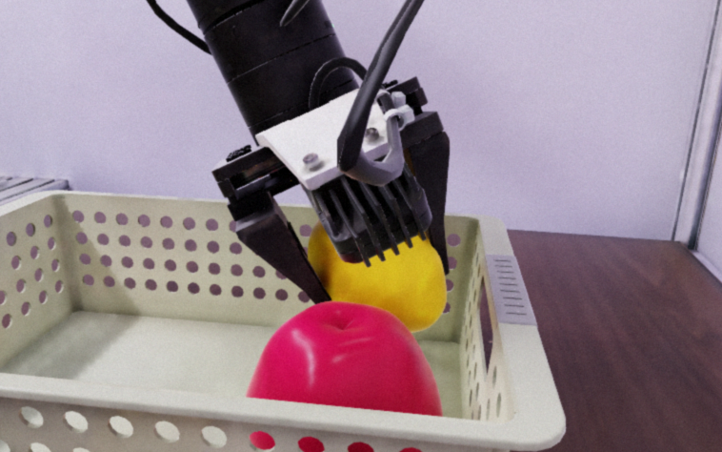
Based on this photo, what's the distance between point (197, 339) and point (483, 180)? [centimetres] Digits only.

39.5

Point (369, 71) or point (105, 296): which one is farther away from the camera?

point (105, 296)

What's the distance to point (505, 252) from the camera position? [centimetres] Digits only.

29.4

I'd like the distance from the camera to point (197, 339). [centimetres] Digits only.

36.8

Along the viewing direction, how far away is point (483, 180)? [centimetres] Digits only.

65.8

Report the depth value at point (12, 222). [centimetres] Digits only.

34.2

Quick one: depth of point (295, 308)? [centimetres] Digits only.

37.9

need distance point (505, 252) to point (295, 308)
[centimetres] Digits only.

14.8

